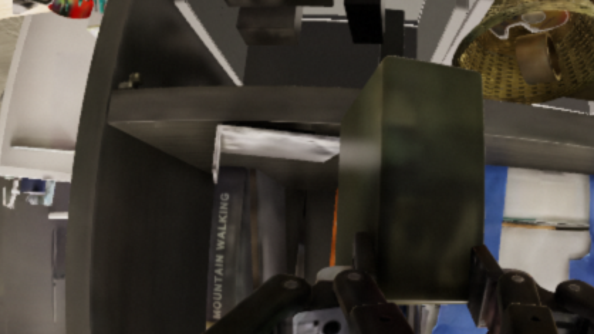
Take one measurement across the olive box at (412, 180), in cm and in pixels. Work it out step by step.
Real size: about 9.1 cm
Edges: (407, 303), (417, 59)
Size in the image = sqrt((417 - 407)^2 + (303 - 59)^2) = 244 px
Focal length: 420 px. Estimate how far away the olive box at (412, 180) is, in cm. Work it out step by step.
Depth = focal length * real size / size in the image = 420 * 9.1 / 244 = 15.7 cm
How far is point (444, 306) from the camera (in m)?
0.360
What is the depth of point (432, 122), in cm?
15.0
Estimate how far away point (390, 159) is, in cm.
14.6
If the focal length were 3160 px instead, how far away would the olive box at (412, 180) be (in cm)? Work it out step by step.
Depth = focal length * real size / size in the image = 3160 * 9.1 / 244 = 117.9 cm
